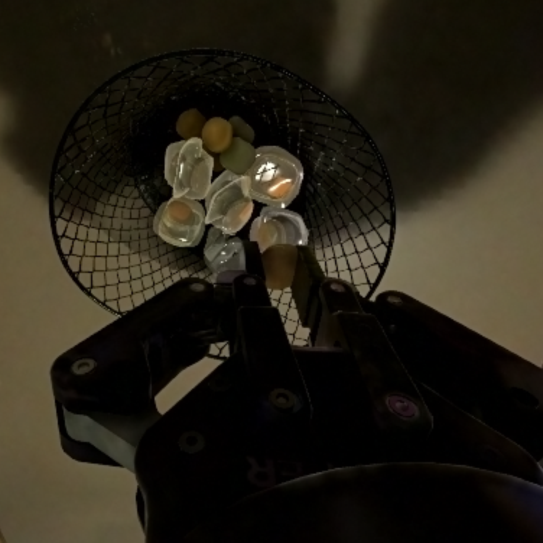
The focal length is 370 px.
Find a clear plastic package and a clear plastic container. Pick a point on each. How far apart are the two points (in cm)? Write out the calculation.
Clear plastic package: pixel (192, 159), depth ~ 26.0 cm
Clear plastic container: pixel (273, 182), depth ~ 26.5 cm
Offset in the image plane ~ 6.0 cm
Depth offset = 26.5 - 26.0 = 0.5 cm
Total distance = sqrt(offset in the image plane**2 + depth offset**2) = sqrt(6.0**2 + 0.5**2) = 6.0 cm
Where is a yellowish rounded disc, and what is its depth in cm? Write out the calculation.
Location: (220, 135)
Opposite edges: (217, 117), (217, 152)
Apparent span = 152 - 117 = 35 px
Actual span ~ 2.5 cm
Distance from the camera = focal length * actual span / apparent span = 370 * 2.5 / 35 = 26.4 cm
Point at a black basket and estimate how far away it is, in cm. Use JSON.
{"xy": [189, 98], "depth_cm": 27.2}
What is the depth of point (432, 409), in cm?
8.5
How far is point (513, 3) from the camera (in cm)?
25.0
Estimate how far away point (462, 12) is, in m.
0.252
